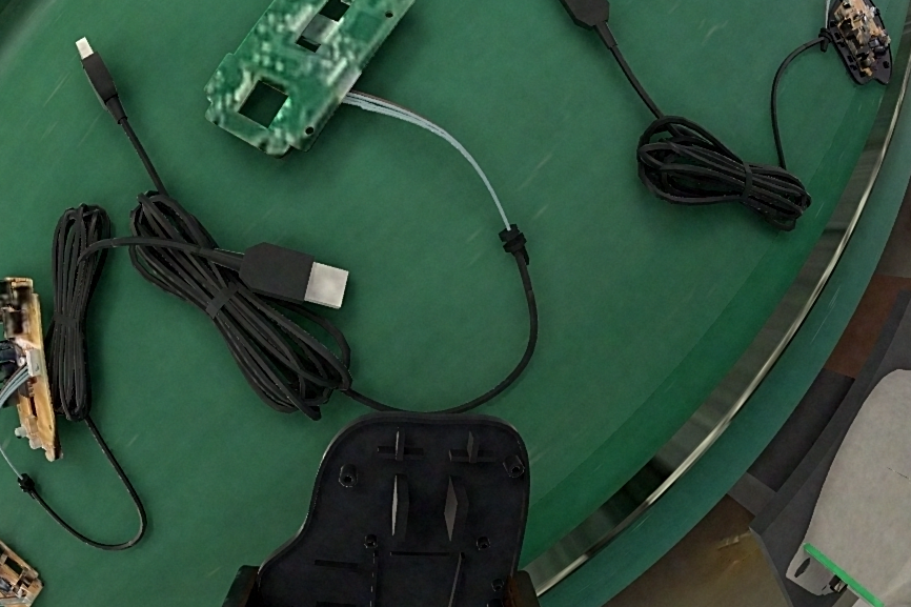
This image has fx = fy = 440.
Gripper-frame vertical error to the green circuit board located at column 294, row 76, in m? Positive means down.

-0.153

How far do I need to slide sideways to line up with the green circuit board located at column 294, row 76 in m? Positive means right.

-0.030

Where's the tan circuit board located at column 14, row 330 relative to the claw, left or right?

left

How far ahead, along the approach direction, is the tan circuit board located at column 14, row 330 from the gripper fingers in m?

0.024

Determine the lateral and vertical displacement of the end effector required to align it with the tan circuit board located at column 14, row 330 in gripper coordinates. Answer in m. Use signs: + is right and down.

(-0.150, -0.069)

